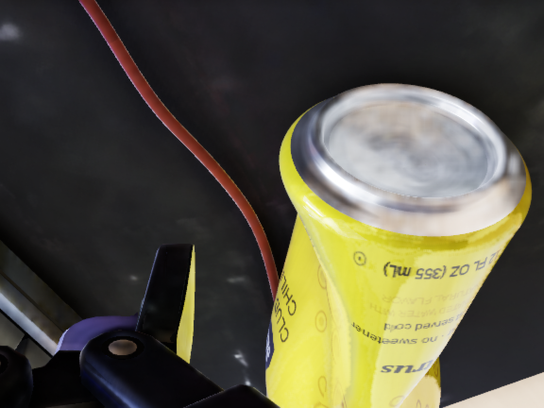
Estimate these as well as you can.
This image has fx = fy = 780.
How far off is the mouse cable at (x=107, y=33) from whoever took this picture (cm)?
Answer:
22 cm.
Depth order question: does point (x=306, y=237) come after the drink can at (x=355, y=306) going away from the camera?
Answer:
Yes.
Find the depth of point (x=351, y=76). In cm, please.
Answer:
24 cm.
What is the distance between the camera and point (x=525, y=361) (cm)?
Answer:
31 cm.
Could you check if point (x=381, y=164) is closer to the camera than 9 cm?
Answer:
No.
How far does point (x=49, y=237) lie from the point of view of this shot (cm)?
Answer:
28 cm.
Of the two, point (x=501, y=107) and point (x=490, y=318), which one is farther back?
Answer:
Point (x=490, y=318).
